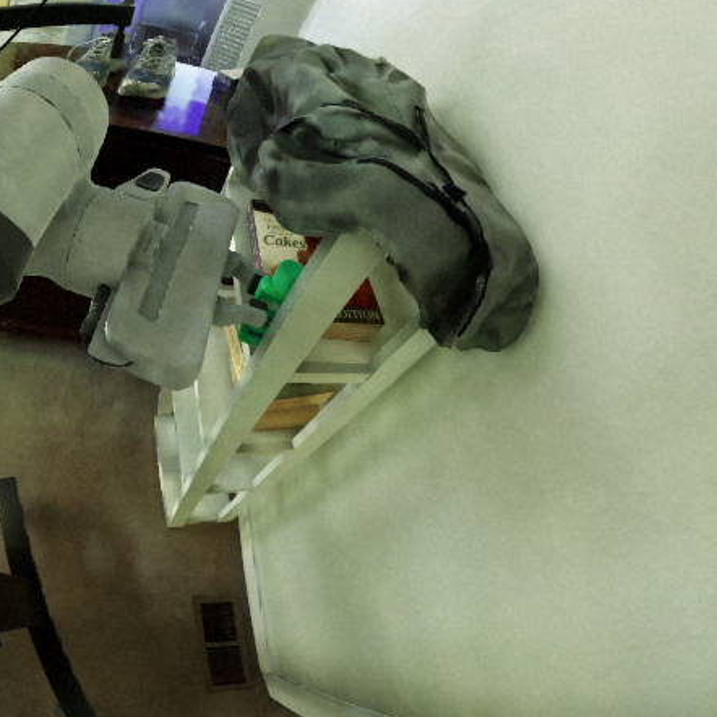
Between the green shampoo bottle near (291, 271) and the blue grey sneaker near (163, 68), the one lying at greater depth is the blue grey sneaker.
As the crow flies, the blue grey sneaker near (163, 68) to the green shampoo bottle near (291, 271) is 0.726 m.
The actual distance between the point at (73, 221) and the point at (558, 695) is close to 0.539 m.
Of the two, the point at (558, 695) and the point at (708, 226), the farther is the point at (558, 695).
Along the camera's viewing axis, the point at (73, 221) is 0.219 m out.
Relative to the camera, the point at (77, 218) sits at a depth of 0.220 m.
Seen from the camera, the point at (309, 133) lies at a depth of 0.247 m.
